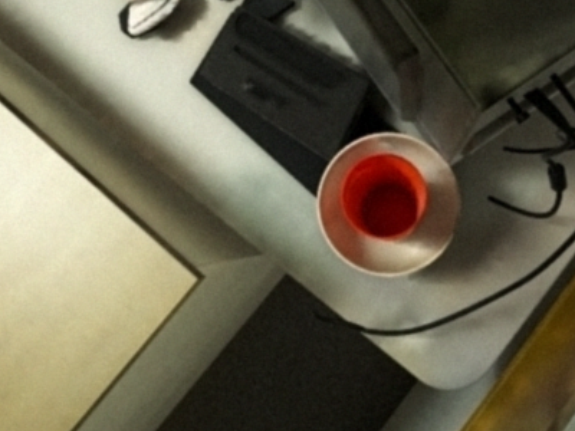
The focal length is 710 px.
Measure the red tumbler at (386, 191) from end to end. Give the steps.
Real span ~ 8.5 cm
Edges: (365, 234), (403, 158)
Span in pixels = sqrt((403 - 365)**2 + (234 - 158)**2) = 85 px
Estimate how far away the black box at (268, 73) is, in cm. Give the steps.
Real span ~ 18.5 cm
Edges: (215, 42), (356, 124)
Span in pixels = sqrt((356 - 215)**2 + (124 - 42)**2) = 163 px
Depth = focal length * real span / span in pixels = 710 * 18.5 / 163 = 80.6 cm
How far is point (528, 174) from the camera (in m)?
0.82
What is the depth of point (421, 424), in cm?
115.3
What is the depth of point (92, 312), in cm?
65.9
